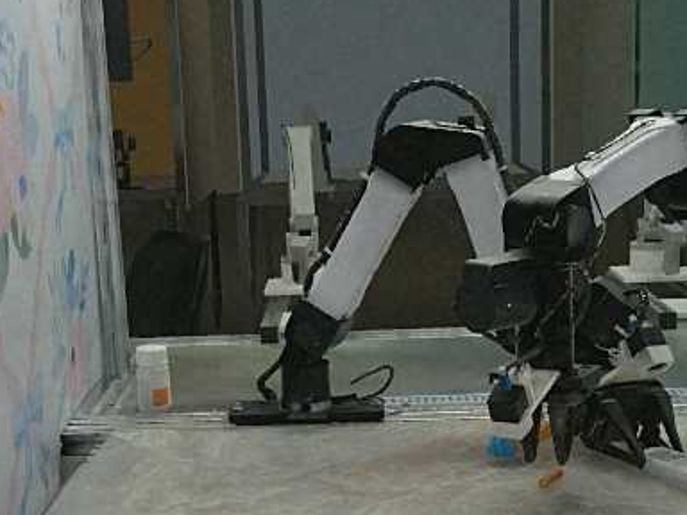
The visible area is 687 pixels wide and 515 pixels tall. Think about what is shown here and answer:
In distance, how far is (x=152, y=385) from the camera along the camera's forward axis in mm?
1676

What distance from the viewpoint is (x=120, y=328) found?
1.87 meters

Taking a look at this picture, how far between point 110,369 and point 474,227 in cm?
65.3

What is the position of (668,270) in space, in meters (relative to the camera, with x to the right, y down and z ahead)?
(0.568, 0.025, 2.245)

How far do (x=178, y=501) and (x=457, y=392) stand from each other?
534 millimetres

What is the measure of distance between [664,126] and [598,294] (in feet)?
0.70

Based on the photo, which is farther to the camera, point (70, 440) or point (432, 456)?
point (70, 440)

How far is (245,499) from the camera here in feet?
4.36

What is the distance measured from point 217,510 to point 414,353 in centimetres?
75.0

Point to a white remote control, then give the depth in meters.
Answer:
(673,469), 1.326 meters

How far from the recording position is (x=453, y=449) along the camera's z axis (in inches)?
58.27

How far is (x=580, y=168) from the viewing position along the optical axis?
52.29 inches

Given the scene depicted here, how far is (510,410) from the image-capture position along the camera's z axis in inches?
48.19

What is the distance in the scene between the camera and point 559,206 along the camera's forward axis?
4.143 feet

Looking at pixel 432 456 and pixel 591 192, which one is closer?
pixel 591 192

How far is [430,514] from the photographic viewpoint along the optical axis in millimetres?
1265

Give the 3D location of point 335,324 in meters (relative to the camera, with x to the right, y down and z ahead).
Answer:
(-0.010, 0.084, 1.575)
